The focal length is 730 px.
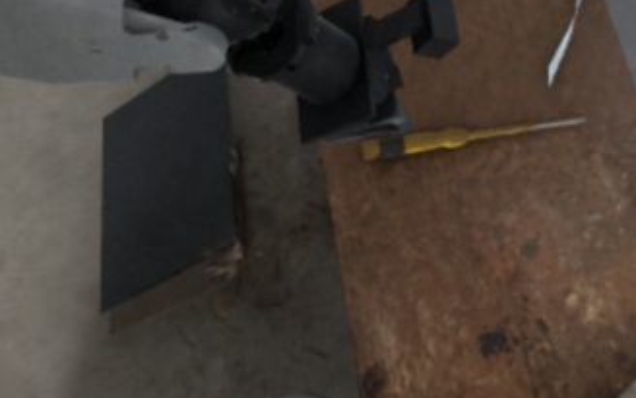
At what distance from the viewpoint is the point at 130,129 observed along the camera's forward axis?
125.7 cm

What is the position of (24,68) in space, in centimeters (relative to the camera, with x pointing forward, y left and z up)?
(45.0, 18.1, 8.1)

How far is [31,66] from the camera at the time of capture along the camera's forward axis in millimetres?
447

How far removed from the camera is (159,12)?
17.10 inches

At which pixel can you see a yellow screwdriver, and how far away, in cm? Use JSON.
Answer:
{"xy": [448, 140], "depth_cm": 67.6}

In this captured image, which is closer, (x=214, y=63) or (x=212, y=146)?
(x=214, y=63)

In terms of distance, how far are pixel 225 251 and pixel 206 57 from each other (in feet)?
2.448

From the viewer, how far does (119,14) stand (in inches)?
15.85

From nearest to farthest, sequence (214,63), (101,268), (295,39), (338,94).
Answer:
1. (214,63)
2. (295,39)
3. (338,94)
4. (101,268)

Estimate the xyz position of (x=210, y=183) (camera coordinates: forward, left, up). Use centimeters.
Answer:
(120.0, 17.5, 2.8)

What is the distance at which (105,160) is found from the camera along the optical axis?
1.247 m

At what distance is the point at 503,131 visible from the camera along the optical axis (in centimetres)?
67.5

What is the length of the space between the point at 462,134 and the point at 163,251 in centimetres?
64.5

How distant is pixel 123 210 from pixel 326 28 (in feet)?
2.610

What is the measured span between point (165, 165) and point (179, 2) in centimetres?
81.6

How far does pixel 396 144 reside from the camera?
680 mm

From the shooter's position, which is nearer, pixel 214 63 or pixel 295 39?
pixel 214 63

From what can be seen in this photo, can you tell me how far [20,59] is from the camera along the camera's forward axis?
1.449 ft
